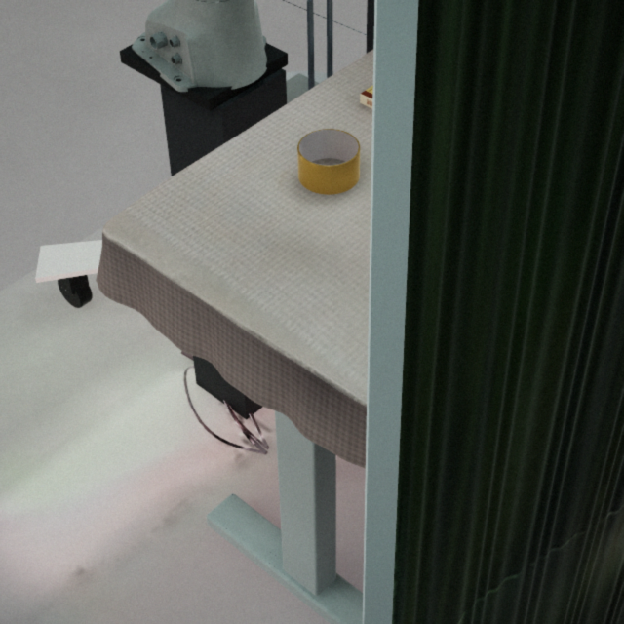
| pixel (213,119) z distance from camera (feet) | 6.0 |
| camera-nearest of the yellow tape roll @ (308,148) and pixel (254,529) | yellow tape roll @ (308,148) |
| pixel (256,555) depth value (feet) | 6.7 |
| the yellow tape roll @ (308,148) distance from pixel (213,119) (feet) | 0.7 |
| measured depth of pixel (175,60) (feet) | 5.9 |
| measured depth of pixel (209,15) (feet) | 5.7 |
